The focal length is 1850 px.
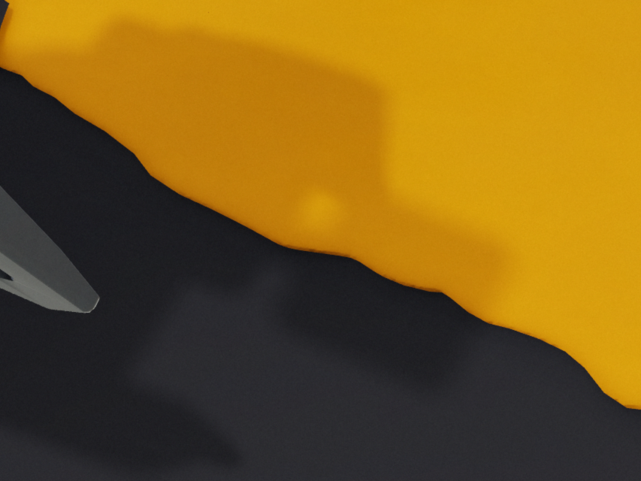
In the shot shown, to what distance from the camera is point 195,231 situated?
1.567 ft

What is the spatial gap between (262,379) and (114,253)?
0.052m

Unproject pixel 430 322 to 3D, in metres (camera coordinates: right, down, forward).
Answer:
(0.028, 0.021, 0.469)

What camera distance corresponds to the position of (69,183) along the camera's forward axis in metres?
0.482

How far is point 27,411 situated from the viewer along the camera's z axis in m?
0.449

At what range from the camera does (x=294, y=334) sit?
0.465 metres

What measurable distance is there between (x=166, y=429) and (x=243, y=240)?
0.187 ft

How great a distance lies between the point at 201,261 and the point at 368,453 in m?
0.067

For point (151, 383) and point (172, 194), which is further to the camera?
point (172, 194)

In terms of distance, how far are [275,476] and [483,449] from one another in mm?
52

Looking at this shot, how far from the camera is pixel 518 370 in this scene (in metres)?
0.464

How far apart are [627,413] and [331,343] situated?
0.076 metres

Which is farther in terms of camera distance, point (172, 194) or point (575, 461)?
point (172, 194)

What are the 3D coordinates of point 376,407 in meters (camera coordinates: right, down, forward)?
(0.014, 0.041, 0.456)

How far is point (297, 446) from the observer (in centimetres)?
44.9

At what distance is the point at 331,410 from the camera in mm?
455

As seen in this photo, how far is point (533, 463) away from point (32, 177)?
149mm

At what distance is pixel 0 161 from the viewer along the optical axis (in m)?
0.484

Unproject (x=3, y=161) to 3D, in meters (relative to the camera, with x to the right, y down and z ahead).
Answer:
(-0.083, -0.021, 0.484)

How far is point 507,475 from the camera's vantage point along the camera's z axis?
1.474 ft
